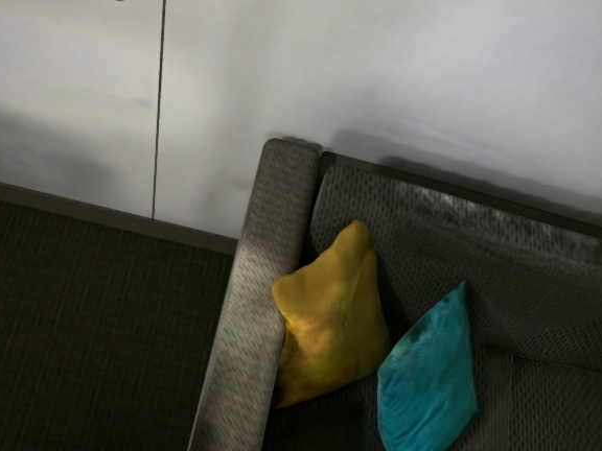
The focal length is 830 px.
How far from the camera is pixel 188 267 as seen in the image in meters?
2.258

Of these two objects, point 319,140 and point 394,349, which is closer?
point 394,349

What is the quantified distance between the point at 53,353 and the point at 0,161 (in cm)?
49.1

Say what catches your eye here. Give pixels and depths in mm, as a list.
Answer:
- yellow cushion (343, 275): 1559 mm
- teal cushion (441, 392): 1572 mm

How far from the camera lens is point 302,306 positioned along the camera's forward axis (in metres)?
1.521

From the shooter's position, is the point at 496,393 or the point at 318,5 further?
the point at 496,393

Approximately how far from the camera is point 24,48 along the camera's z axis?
5.462 ft

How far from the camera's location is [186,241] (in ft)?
7.457

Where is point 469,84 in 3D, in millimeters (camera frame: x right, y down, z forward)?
(309, -260, 1513)

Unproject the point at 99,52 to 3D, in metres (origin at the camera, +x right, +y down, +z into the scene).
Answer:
(-0.389, -0.335, 1.633)

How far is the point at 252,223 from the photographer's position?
1.629m

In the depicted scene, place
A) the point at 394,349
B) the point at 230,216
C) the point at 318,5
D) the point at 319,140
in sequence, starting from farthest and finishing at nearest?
the point at 230,216 → the point at 319,140 → the point at 394,349 → the point at 318,5

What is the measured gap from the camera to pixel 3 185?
7.131 ft

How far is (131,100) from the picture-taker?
1.755 metres

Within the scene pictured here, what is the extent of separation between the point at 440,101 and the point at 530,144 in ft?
0.706

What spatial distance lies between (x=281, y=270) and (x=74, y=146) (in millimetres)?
665

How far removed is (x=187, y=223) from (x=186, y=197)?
138 mm

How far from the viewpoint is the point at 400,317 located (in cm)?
179.7
